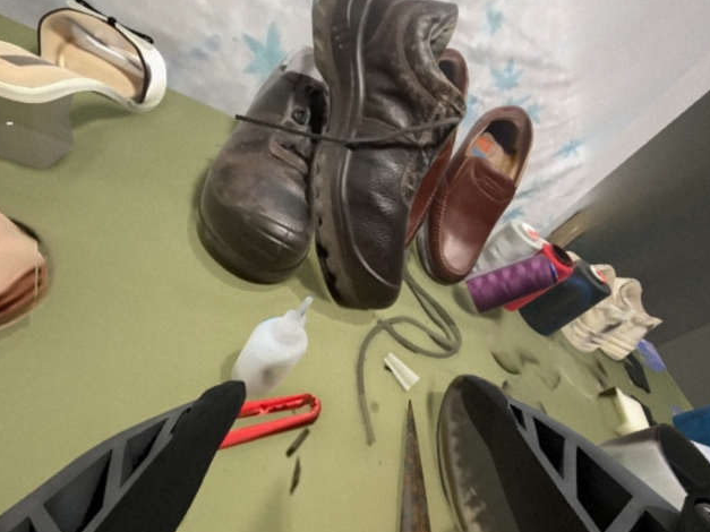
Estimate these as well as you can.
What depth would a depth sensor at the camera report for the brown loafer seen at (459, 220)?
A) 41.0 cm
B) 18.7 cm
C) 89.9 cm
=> A
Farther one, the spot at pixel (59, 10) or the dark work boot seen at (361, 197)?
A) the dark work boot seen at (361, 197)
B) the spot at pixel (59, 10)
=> B
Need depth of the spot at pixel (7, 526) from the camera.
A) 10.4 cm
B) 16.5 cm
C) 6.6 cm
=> C
